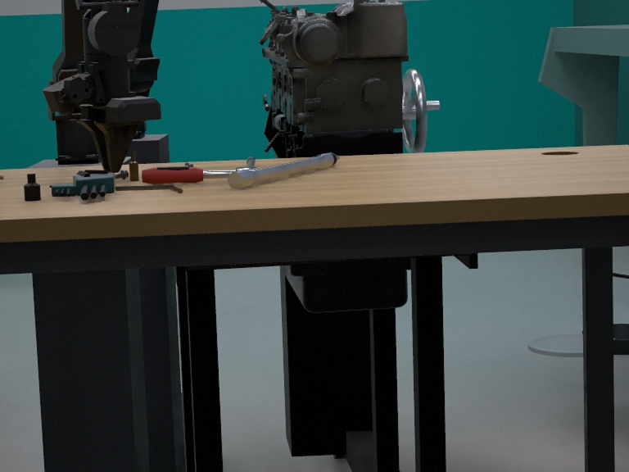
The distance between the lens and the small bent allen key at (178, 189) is 191 cm.
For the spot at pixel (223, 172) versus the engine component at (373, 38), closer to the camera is the spot at pixel (223, 172).
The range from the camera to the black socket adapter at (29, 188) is 188 cm.
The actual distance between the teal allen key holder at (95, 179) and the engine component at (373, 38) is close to 65 cm.
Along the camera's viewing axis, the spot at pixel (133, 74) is 278 cm out.
